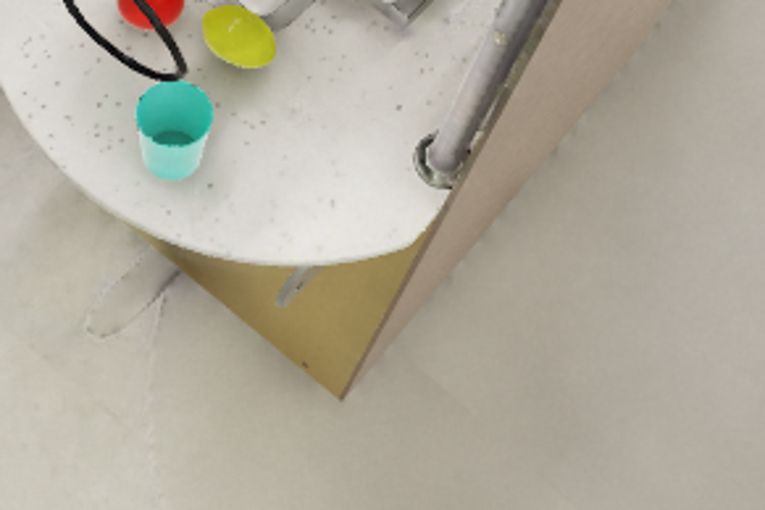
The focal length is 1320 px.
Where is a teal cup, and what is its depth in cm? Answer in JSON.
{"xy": [166, 138], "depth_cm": 91.4}
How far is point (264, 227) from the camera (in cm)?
90.7
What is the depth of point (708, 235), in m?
1.655
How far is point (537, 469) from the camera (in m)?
1.463
